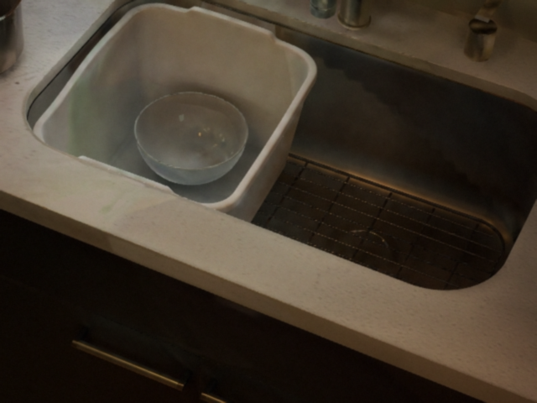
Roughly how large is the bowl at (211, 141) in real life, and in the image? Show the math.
Actual size: about 16.7 cm
Edges: (135, 138), (247, 138)
Size in pixels = 247 - 135 = 112 px
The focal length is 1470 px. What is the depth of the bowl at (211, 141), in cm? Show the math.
Depth = focal length * actual size / size in pixels = 1470 * 16.7 / 112 = 219.2 cm
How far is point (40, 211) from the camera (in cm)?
186.0
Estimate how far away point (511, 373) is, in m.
1.71
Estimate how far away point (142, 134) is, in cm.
220.7
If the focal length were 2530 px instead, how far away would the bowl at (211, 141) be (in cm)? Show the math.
Depth = focal length * actual size / size in pixels = 2530 * 16.7 / 112 = 377.2 cm
